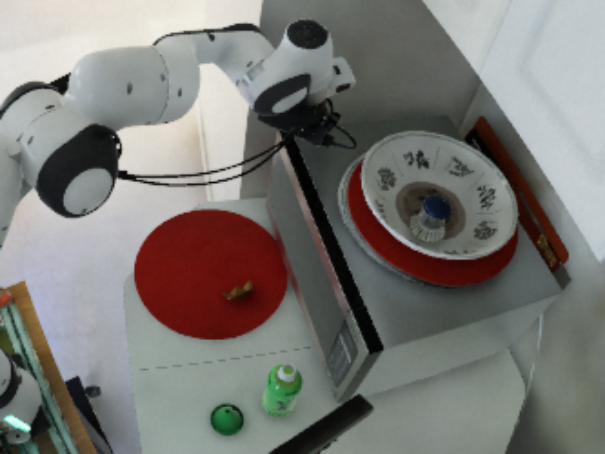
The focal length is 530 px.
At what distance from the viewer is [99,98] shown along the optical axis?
0.587 metres

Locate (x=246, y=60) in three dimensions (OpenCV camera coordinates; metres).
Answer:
(-0.097, -0.275, 0.842)

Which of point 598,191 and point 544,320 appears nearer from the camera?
point 598,191

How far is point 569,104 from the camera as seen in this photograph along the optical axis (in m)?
0.550

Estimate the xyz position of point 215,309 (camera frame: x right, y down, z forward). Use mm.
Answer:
(-201, 191, 1191)

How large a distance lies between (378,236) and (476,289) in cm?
21.5

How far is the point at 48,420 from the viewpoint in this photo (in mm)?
899

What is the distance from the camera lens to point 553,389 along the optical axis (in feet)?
3.558

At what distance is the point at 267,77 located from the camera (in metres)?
0.829

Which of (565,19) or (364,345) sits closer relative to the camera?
(565,19)

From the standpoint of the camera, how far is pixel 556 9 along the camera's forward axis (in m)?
0.539

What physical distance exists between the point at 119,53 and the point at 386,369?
71.8cm

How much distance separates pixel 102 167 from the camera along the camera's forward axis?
0.581 m

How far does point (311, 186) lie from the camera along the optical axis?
1.063 m

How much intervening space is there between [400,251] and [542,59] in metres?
0.481

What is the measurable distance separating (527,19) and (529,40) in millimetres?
29

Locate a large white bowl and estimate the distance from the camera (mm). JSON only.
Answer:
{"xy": [420, 160], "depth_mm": 1107}
